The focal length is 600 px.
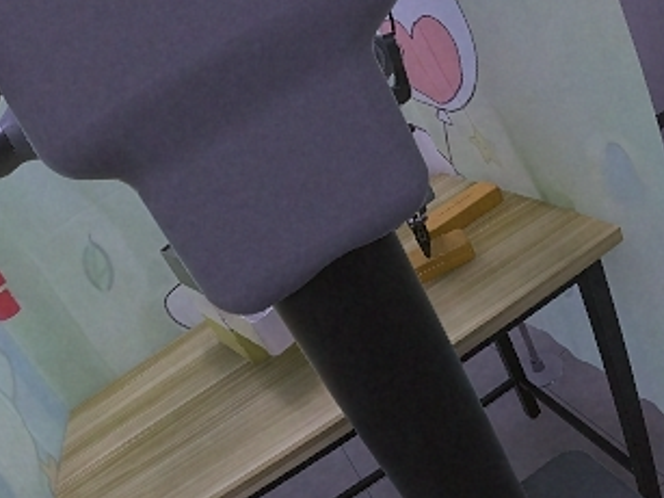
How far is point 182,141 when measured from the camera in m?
0.401

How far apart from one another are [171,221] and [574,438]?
1.327 m

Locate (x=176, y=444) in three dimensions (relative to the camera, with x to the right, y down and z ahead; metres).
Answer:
(-0.248, 0.300, 0.875)

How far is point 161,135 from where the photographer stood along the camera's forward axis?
0.390 m

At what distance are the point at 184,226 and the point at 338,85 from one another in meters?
0.150

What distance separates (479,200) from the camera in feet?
3.370

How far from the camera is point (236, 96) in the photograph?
40.0 centimetres

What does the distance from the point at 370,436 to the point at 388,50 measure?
1.698 feet

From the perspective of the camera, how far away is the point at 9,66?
1.123 feet

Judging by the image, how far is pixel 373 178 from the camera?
1.479ft

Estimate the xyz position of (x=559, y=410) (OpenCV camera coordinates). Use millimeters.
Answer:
(538, 383, 1309)

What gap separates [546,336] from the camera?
5.965 feet

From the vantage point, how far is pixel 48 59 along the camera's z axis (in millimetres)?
344

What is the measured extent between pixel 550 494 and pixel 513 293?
1.604ft

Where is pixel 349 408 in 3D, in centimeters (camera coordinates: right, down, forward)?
(1.5, 14.9, 54.5)

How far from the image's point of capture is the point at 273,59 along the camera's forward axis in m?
0.395

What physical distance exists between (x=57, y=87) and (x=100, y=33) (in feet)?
0.143
